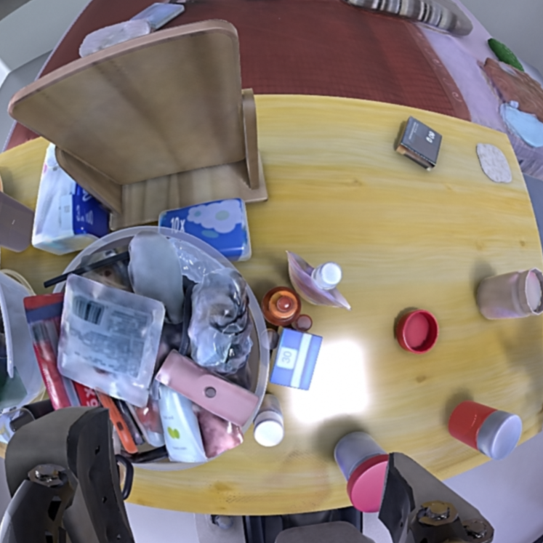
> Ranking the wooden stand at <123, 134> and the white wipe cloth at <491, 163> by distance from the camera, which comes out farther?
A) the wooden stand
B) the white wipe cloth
B
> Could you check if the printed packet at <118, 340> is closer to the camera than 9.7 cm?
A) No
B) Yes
A
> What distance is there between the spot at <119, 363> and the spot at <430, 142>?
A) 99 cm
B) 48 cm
B
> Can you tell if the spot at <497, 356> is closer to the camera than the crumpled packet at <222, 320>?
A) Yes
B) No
B
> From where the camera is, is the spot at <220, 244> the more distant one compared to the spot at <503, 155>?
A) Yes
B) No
B
